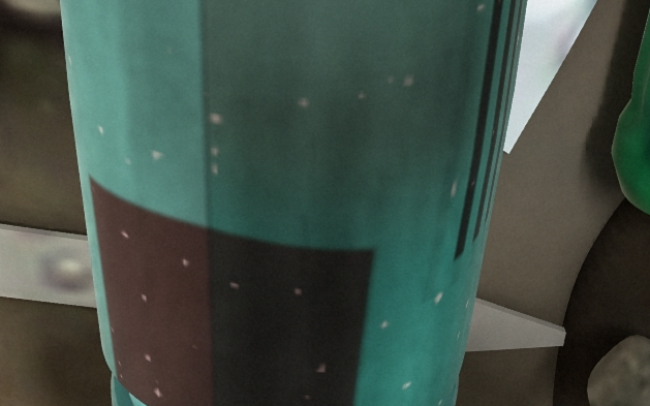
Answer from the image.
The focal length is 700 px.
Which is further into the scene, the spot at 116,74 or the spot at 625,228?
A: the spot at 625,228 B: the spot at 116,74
A
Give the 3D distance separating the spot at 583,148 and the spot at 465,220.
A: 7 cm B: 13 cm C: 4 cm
A
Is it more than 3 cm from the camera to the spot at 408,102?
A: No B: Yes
B
